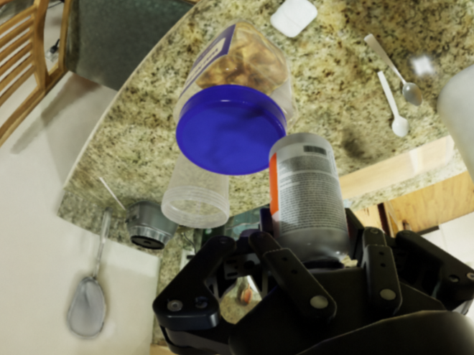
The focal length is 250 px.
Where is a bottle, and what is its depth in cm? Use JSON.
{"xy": [314, 237], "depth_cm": 12.7}
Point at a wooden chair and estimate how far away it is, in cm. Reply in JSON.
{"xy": [93, 46], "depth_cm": 56.6}
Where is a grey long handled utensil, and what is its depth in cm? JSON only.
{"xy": [91, 308], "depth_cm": 60.4}
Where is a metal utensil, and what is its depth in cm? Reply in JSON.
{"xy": [409, 87], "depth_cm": 36.0}
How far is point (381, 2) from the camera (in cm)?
24.5
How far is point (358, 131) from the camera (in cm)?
46.3
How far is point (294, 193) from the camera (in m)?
0.145
